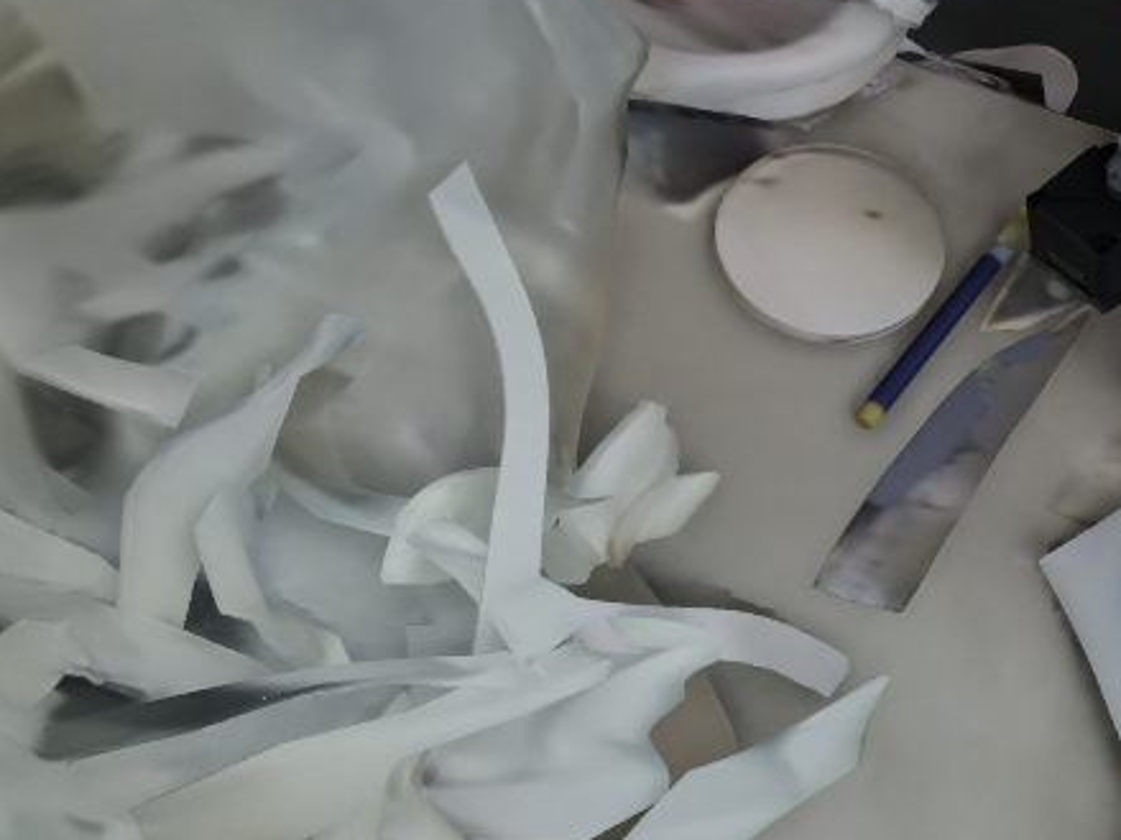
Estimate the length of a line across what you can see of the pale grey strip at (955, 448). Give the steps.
Actual size: about 2.4 cm
Edge pixels: (922, 427), (987, 469)
Apparent size = sqrt((987 - 922)^2 + (469 - 427)^2) = 77 px
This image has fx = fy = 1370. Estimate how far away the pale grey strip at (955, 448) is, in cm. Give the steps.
Distance = focal length * actual size / apparent size = 1370 * 2.4 / 77 = 42.7 cm
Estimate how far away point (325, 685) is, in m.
0.345
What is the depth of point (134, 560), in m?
0.390
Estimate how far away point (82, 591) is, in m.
0.399
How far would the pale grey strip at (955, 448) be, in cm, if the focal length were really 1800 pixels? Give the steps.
Distance = focal length * actual size / apparent size = 1800 * 2.4 / 77 = 56.1 cm
